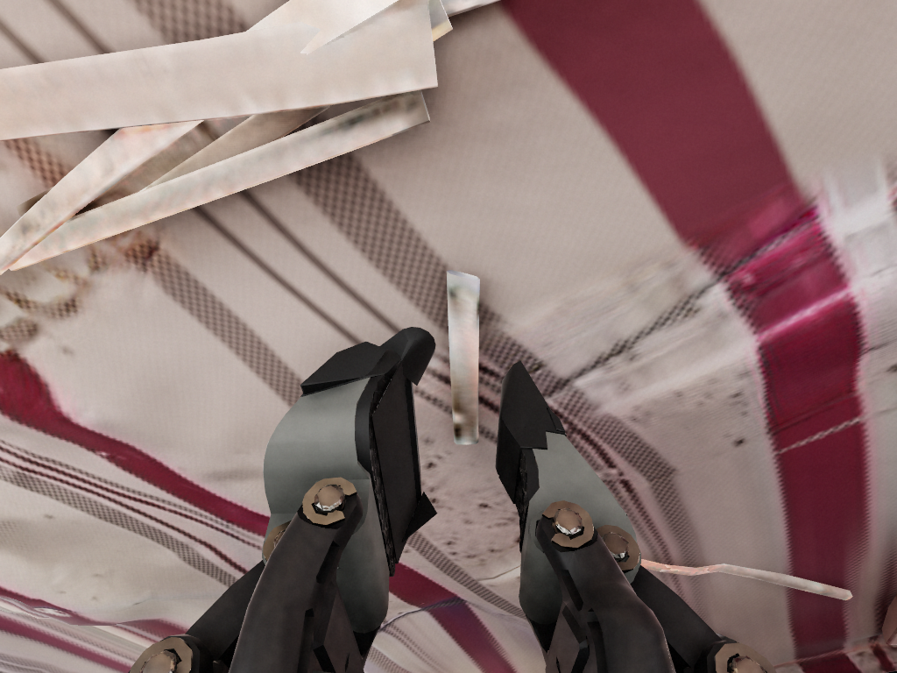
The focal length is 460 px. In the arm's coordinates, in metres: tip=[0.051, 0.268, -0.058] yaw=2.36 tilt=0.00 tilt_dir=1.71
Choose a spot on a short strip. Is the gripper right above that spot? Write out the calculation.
Short strip: pixel (462, 392)
Spot straight below the gripper: (464, 370)
Error right in the picture ≈ -0.001 m
Error up in the picture ≈ -0.009 m
Picture right, in the arm's axes = (cos(yaw), sin(yaw)) = (cos(2.36), sin(2.36)) = (-0.710, 0.704)
Picture up, in the arm's axes = (-sin(yaw), cos(yaw)) = (-0.704, -0.710)
Move = error right * picture right + error up * picture up = -0.001 * (-0.710, 0.704) + (-0.009) * (-0.704, -0.710) = (0.007, 0.006) m
New position = tip + move = (0.051, 0.268) + (0.007, 0.006) = (0.058, 0.274) m
Distance to move = sqrt(0.007^2 + 0.006^2) = 0.009 m
Lined up (within 0.02 m)? 0.009 < 0.02, so yes
